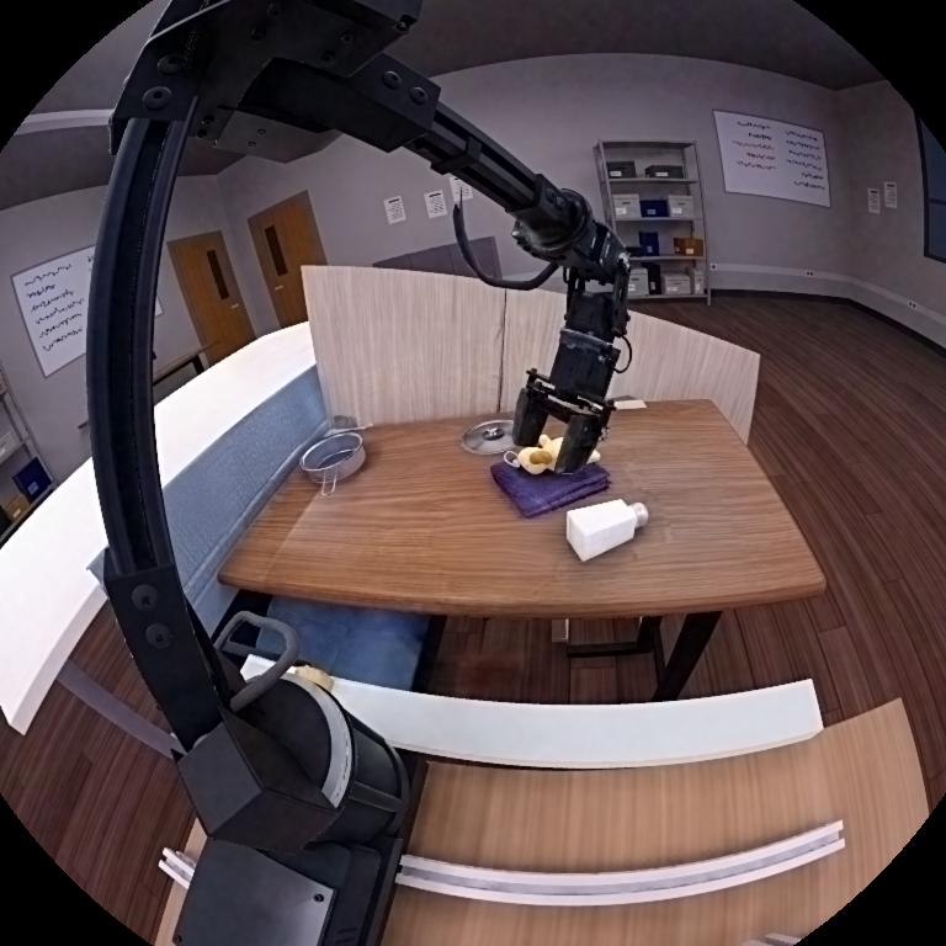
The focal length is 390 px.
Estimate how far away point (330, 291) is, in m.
0.518
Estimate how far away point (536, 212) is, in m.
0.182
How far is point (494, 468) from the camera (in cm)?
45.6
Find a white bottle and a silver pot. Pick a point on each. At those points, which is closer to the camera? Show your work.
White bottle: at (591, 533), depth ≈ 31.1 cm
Silver pot: at (336, 448), depth ≈ 58.6 cm
Compare the depths: 31.1 < 58.6
Answer: white bottle
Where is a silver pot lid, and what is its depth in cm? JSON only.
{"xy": [497, 442], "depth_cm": 51.5}
